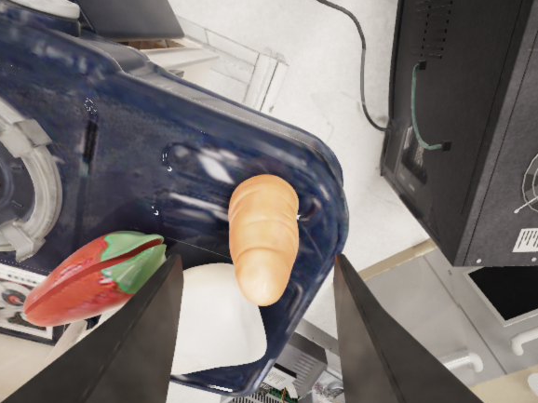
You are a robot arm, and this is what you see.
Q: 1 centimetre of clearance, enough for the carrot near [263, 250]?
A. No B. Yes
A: A. No
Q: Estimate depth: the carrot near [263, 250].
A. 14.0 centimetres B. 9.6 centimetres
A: B. 9.6 centimetres
